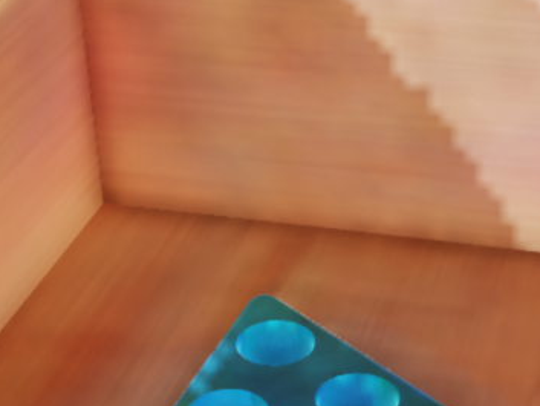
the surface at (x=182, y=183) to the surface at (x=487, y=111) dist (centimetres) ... 6.4
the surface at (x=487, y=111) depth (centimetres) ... 25.9
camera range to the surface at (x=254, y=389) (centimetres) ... 22.0
